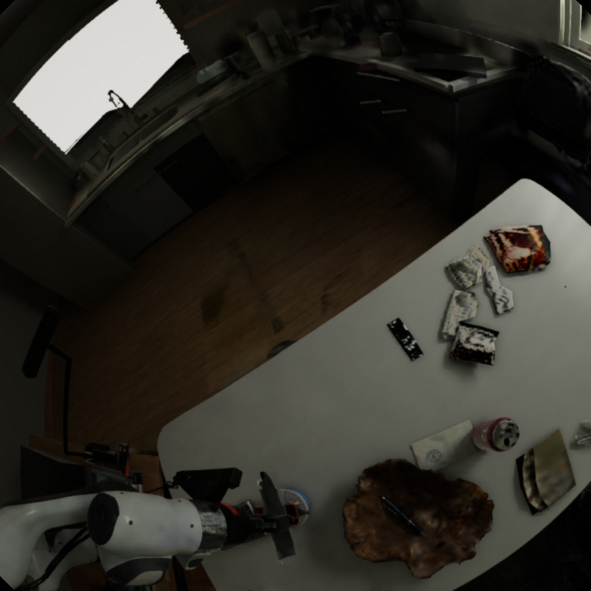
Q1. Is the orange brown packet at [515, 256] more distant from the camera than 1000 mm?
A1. no

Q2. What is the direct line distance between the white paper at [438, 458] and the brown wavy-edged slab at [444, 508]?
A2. about 114 mm

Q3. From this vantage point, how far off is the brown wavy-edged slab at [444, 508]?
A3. about 397 mm

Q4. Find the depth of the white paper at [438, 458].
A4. about 468 mm

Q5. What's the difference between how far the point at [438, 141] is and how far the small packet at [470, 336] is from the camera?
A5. about 515 mm

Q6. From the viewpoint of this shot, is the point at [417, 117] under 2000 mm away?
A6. yes

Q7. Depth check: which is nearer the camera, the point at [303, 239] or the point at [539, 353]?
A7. the point at [539, 353]

